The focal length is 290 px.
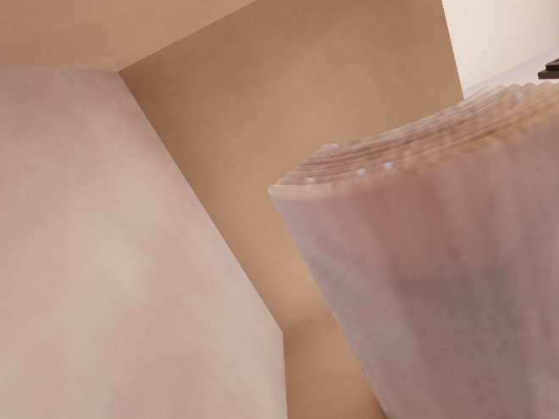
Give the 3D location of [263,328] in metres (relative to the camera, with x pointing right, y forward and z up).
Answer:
(-0.015, 0.313, -0.120)

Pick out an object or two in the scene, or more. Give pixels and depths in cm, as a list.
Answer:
- ribbed vase (500, 335): 13.3 cm

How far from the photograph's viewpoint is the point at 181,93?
0.246 m

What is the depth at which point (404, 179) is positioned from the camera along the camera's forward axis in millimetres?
105

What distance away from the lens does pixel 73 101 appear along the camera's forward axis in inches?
6.81

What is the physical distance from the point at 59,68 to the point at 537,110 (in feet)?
0.791

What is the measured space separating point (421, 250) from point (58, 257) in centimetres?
15.1

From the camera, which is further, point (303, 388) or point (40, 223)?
point (303, 388)

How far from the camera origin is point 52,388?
108 mm

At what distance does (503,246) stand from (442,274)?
2.5cm

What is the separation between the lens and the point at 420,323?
0.468 ft

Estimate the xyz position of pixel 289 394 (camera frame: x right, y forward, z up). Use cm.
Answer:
(1.1, 29.6, -17.5)

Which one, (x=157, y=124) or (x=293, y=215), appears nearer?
(x=293, y=215)

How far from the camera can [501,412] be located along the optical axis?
0.159 meters

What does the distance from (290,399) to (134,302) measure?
205 mm

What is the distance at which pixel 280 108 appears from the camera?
0.254 metres

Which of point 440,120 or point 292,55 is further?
point 292,55

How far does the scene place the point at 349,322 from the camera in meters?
0.178
